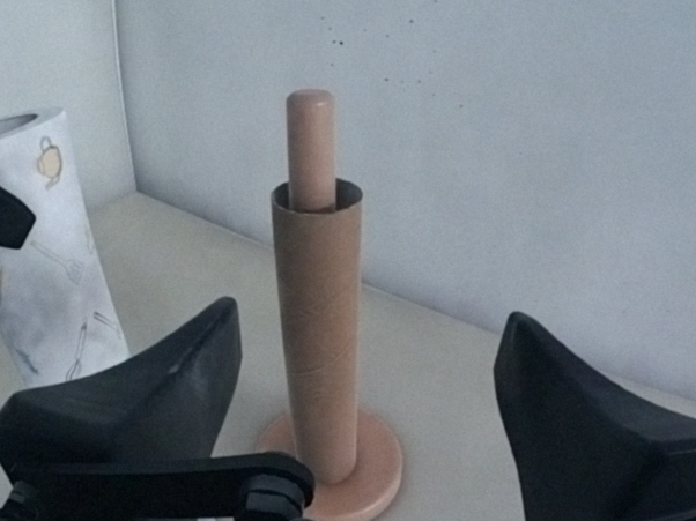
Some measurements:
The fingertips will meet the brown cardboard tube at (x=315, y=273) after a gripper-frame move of 31 mm to the left, 41 mm down and 118 mm forward.
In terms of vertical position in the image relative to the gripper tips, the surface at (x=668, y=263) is further up.
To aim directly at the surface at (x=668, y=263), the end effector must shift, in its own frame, down.
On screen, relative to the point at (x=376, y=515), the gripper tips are higher.
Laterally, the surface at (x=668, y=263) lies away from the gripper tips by 290 mm to the right.
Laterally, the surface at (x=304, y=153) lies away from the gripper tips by 34 mm to the left.
